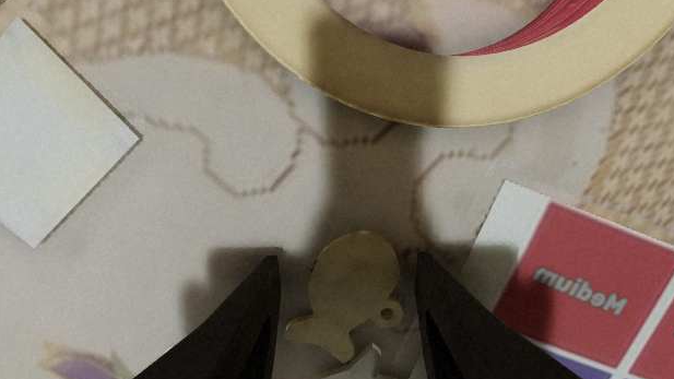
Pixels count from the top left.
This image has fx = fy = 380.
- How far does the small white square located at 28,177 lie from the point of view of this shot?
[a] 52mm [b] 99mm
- b
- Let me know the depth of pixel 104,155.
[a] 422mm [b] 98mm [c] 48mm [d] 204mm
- b
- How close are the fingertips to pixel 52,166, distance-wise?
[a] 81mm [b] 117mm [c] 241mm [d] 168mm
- a
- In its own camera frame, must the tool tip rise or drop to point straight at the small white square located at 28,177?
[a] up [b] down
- a
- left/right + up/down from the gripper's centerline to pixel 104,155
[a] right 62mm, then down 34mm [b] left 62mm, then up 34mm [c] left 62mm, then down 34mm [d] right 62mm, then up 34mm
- b
